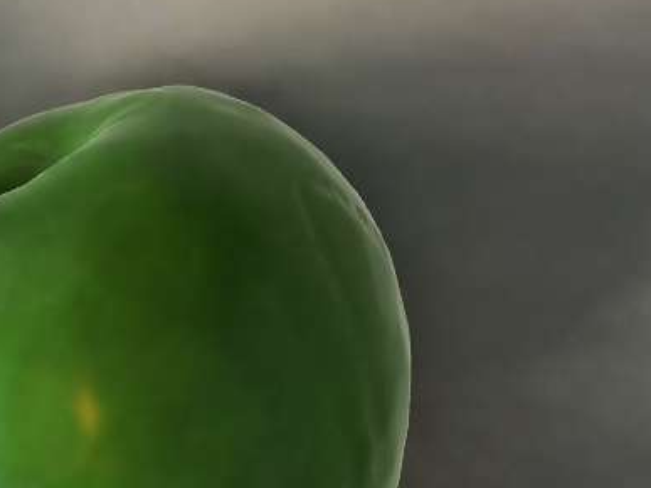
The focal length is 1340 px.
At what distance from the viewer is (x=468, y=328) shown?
218mm

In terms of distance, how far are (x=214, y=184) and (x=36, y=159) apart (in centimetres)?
3.7

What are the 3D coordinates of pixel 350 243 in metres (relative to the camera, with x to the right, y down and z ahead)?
(0.003, 0.000, 0.163)

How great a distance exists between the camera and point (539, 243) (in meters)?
0.21

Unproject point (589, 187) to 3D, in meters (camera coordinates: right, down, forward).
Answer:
(0.042, -0.009, 0.212)

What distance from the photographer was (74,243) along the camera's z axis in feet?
0.48

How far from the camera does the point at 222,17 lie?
20.7 cm

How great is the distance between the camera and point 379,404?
161 mm

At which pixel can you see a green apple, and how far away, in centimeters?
(169, 460), 14.3 centimeters

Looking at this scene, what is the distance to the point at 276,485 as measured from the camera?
15.0 centimetres

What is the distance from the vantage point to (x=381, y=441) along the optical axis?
0.534 ft

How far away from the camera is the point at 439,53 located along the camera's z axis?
207mm
